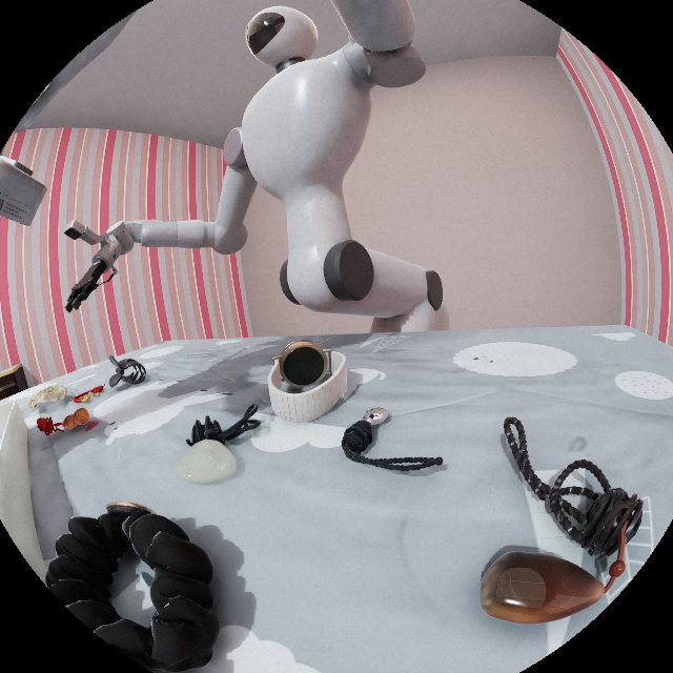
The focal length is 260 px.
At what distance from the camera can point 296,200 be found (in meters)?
0.405

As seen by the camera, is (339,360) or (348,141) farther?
(348,141)

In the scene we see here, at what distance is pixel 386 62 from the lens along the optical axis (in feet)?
0.778

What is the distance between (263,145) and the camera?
1.177 ft

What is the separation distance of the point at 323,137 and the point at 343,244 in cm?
18.1

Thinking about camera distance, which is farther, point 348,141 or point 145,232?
point 145,232

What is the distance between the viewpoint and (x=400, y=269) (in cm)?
54.6

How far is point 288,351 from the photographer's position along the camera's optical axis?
0.675 ft

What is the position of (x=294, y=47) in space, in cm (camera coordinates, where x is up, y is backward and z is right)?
(60.7, -30.8, -8.7)

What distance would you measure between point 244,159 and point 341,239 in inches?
14.82

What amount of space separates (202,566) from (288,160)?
46.4 centimetres

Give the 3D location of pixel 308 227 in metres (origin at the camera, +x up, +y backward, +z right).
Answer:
(0.178, -0.406, -0.046)

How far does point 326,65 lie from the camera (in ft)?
0.902

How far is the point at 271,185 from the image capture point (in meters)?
0.405

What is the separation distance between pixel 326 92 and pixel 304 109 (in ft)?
0.164

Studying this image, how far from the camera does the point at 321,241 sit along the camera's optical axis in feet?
1.338

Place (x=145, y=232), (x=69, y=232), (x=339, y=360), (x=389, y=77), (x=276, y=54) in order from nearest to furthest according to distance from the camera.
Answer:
(x=339, y=360), (x=389, y=77), (x=276, y=54), (x=69, y=232), (x=145, y=232)
